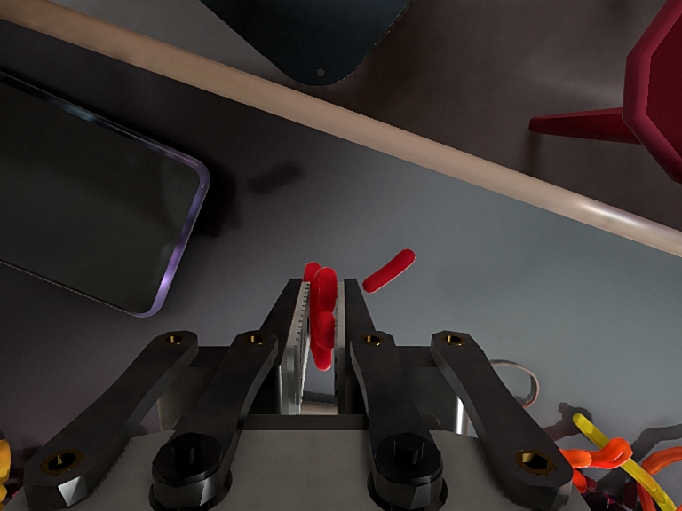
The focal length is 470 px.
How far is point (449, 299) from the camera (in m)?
0.232
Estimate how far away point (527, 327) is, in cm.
23.6
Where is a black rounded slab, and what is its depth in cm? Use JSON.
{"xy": [70, 224], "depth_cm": 21.1}
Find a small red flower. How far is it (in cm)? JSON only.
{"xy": [323, 321], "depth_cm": 16.1}
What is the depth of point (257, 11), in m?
0.649
